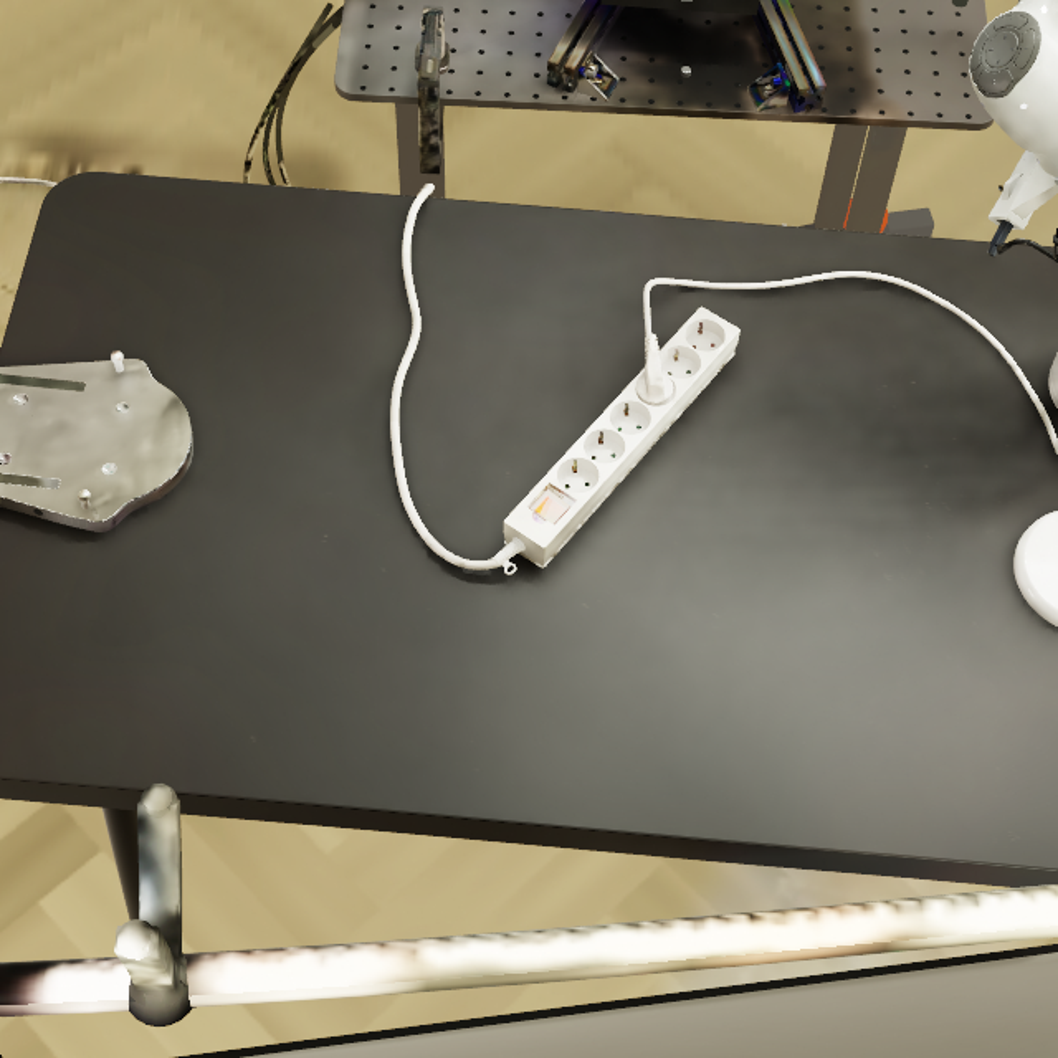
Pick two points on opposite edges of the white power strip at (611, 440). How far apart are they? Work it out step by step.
Physical size ≈ 5.6 cm
Edges: (593, 424), (636, 463)
Size in pixels = sqrt((636 - 593)^2 + (463 - 424)^2) = 58 px
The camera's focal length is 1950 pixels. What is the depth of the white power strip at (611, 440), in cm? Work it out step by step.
Distance = focal length * physical size / size in pixels = 1950 * 5.6 / 58 = 188.3 cm
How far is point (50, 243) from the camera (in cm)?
200.9
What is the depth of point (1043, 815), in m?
1.70
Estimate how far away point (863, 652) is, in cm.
177.7
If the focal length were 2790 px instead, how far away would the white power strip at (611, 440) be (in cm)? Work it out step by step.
Distance = focal length * physical size / size in pixels = 2790 * 5.6 / 58 = 269.4 cm
